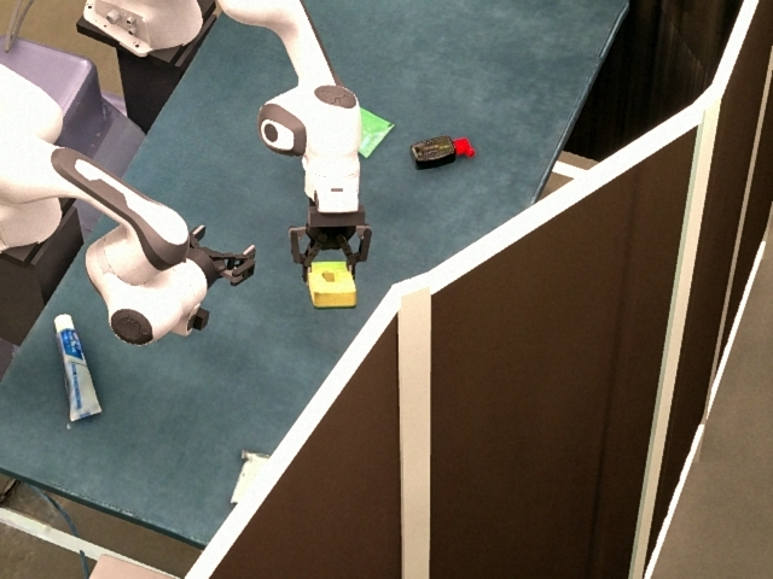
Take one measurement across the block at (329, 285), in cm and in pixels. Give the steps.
True size ≈ 7.5 cm
Edges: (309, 285), (354, 285)
Size in the image = 354 − 309 = 45 px
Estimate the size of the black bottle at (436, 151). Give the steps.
True size ≈ 8.3 cm
Edges: (412, 158), (456, 147)
Size in the image = √((456 − 412)² + (158 − 147)²) = 45 px
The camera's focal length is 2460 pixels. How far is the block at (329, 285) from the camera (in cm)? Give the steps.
Distance from the camera = focal length × true size ÷ size in the image = 2460 × 7.5 ÷ 45 = 410.0 cm
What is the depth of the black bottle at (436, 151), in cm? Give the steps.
Distance from the camera = focal length × true size ÷ size in the image = 2460 × 8.3 ÷ 45 = 453.7 cm
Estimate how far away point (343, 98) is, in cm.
394.8
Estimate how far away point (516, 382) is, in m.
3.465
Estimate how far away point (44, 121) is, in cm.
401.3
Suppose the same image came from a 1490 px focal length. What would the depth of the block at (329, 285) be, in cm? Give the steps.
Distance from the camera = focal length × true size ÷ size in the image = 1490 × 7.5 ÷ 45 = 248.3 cm
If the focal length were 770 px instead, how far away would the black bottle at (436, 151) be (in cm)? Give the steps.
Distance from the camera = focal length × true size ÷ size in the image = 770 × 8.3 ÷ 45 = 142.0 cm
